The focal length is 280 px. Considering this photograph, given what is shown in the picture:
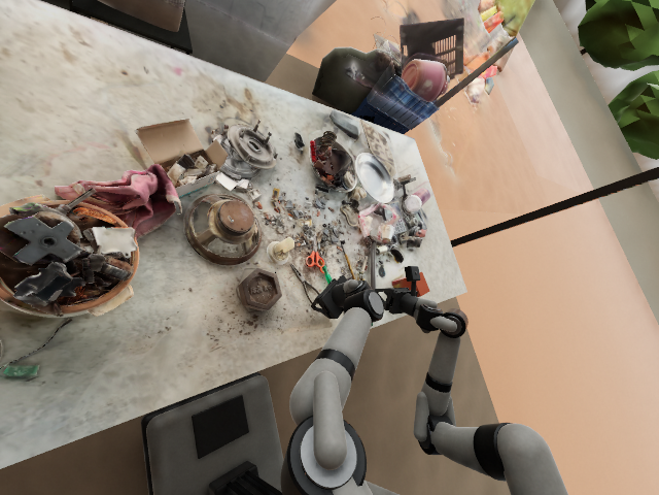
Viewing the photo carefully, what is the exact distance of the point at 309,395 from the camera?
0.354 m

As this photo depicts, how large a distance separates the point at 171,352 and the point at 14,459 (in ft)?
0.803

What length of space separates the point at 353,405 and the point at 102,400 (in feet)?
4.964

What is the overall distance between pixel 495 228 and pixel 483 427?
165.3 cm

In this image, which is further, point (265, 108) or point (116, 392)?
point (265, 108)

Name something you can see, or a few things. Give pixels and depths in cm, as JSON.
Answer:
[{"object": "dark brown hexagonal weight", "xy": [264, 294], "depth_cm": 73.8}, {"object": "dark grey cross-shaped component", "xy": [46, 241], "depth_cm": 44.0}, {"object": "empty steel plate", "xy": [382, 192], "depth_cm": 128.5}]

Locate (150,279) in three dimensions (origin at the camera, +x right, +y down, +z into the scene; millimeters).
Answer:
(-392, 71, 617)

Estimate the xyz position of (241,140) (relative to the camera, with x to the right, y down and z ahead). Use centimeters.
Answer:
(-26.8, -32.4, 85.5)

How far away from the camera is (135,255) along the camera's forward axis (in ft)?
1.783

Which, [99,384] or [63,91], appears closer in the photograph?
[99,384]

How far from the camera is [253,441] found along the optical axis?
115.9 cm

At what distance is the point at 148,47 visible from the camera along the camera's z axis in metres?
0.790

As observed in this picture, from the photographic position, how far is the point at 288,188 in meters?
0.948

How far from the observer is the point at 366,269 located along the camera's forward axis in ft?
3.451

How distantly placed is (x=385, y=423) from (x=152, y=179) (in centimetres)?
194.1

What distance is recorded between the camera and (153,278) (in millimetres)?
621

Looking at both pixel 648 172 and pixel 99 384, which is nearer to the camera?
pixel 99 384

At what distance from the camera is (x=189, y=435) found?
1.035 meters
